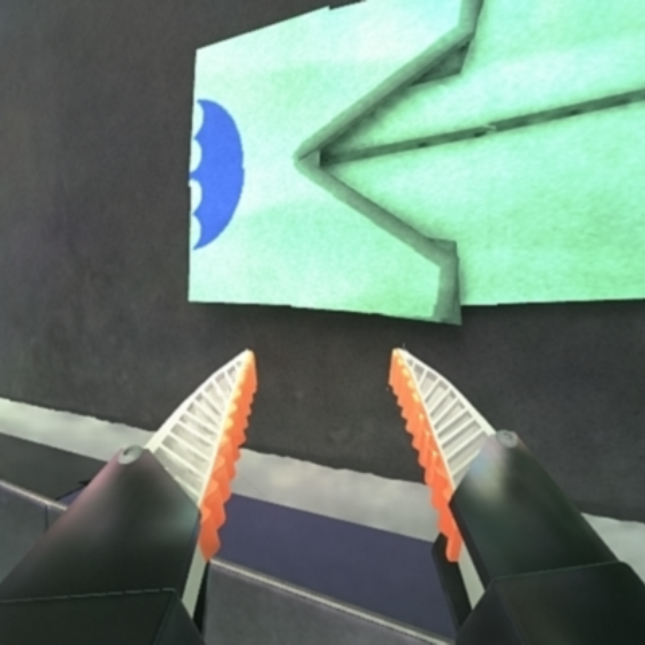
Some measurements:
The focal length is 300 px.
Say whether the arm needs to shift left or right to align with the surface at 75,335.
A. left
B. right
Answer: A.
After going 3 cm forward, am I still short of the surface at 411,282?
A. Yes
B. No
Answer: A.
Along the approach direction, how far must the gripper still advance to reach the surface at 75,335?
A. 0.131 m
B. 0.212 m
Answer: A.
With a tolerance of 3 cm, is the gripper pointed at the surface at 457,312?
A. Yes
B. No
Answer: B.
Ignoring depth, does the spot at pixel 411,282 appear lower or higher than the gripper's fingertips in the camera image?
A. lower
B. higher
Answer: B.
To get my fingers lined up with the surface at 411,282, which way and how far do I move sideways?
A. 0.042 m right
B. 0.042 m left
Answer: A.
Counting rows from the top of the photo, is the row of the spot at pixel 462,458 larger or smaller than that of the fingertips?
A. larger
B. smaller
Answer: A.
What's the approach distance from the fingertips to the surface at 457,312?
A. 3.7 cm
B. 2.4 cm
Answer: A.
